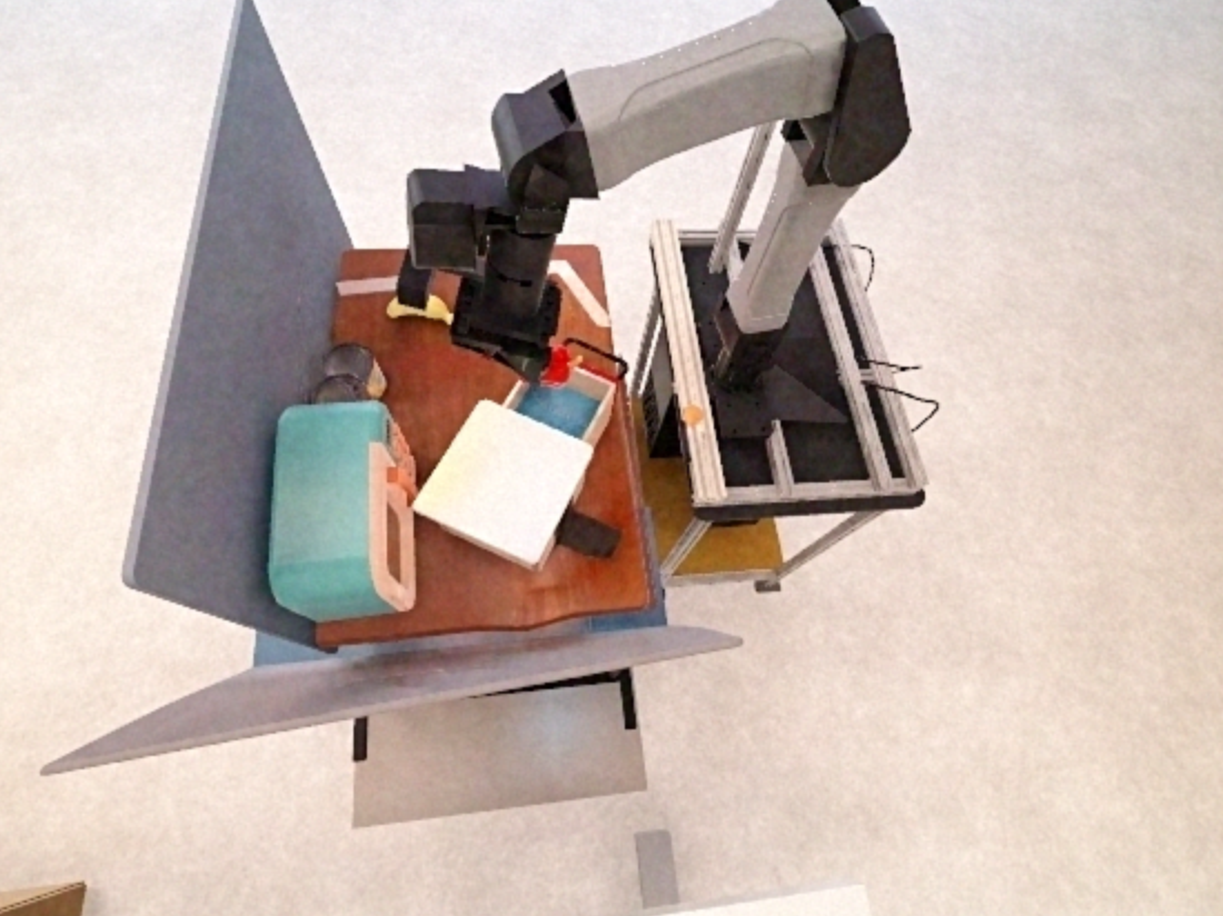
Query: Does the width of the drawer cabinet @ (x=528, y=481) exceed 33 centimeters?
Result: No.
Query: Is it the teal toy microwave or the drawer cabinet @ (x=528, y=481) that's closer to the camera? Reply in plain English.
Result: The teal toy microwave sits closer.
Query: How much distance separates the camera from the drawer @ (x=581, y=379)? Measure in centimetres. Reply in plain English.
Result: About 72.2 centimeters from the camera.
